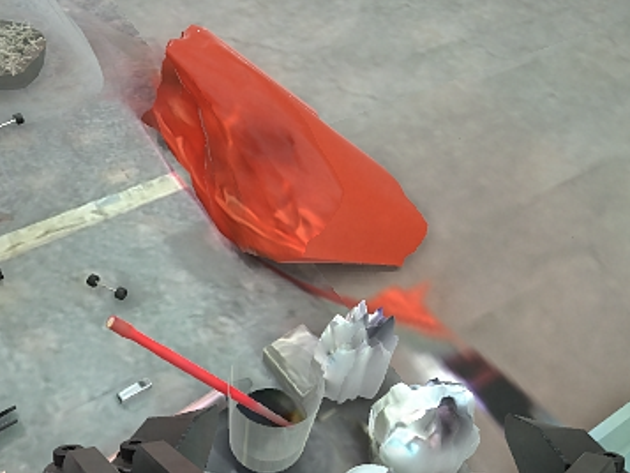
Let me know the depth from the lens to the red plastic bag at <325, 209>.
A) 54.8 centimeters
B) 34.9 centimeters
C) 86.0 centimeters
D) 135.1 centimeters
A) 54.8 centimeters
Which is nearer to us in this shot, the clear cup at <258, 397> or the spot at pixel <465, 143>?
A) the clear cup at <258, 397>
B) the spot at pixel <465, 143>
A) the clear cup at <258, 397>
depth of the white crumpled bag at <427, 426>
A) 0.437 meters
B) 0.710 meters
A) 0.437 meters
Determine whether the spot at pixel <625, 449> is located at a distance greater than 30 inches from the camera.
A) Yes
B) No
B) No
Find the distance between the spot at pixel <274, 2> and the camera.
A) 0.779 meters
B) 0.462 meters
A) 0.779 meters
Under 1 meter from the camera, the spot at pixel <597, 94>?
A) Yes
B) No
A) Yes
